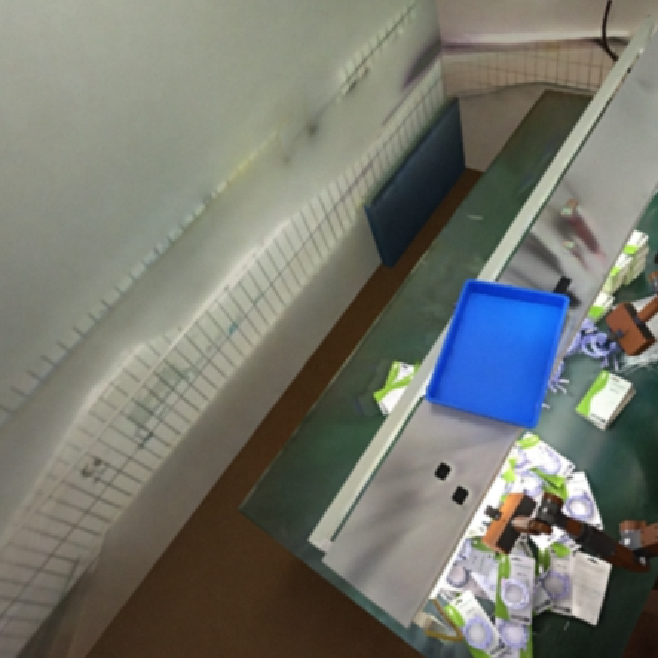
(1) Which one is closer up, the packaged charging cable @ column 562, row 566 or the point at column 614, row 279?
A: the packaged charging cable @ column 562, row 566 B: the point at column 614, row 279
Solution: A
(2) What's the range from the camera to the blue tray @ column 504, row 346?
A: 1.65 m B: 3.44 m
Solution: A
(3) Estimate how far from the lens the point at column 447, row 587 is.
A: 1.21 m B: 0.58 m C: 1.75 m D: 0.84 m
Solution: C
